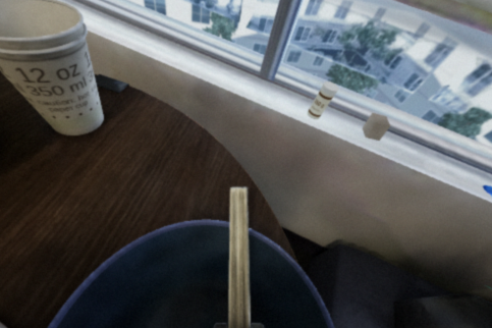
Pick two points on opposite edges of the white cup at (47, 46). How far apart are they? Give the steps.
True size ≈ 9.4 cm
Opposite edges: (11, 82), (81, 13)
Size in the image = √((81 - 11)² + (82 - 13)²) = 98 px
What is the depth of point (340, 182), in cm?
82.2
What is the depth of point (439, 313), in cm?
66.1
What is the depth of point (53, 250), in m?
0.192
